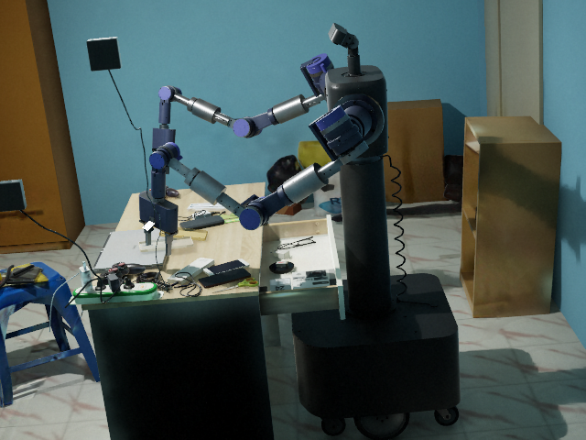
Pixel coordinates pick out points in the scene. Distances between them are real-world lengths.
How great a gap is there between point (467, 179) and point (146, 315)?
2.057 m

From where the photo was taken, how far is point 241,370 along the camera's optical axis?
10.604 feet

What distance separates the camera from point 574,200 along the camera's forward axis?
408.6 cm

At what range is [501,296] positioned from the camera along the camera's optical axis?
443.9 centimetres

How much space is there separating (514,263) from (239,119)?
4.497 ft

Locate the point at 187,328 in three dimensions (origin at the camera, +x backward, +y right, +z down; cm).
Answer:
(-318.0, -33.3, 34.2)

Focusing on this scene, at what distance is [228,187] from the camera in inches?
163.42

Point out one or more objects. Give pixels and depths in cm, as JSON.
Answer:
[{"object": "black smartphone", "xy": [231, 275], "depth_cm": 324.1}, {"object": "long white box", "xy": [200, 263], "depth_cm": 334.6}, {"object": "green white power strip", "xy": [142, 291], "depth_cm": 312.1}]

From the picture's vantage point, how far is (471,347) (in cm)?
423.4

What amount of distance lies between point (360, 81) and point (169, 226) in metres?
0.786

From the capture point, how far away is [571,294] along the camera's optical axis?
426.5 centimetres

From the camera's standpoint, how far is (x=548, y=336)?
4264 millimetres

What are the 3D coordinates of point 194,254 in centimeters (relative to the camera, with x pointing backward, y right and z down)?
(-347.3, -33.9, 11.8)

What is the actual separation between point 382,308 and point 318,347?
32.1 cm

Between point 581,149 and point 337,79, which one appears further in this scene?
point 581,149

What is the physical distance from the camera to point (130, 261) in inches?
134.04

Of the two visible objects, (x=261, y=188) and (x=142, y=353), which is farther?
(x=261, y=188)

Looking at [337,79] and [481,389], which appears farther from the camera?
[481,389]
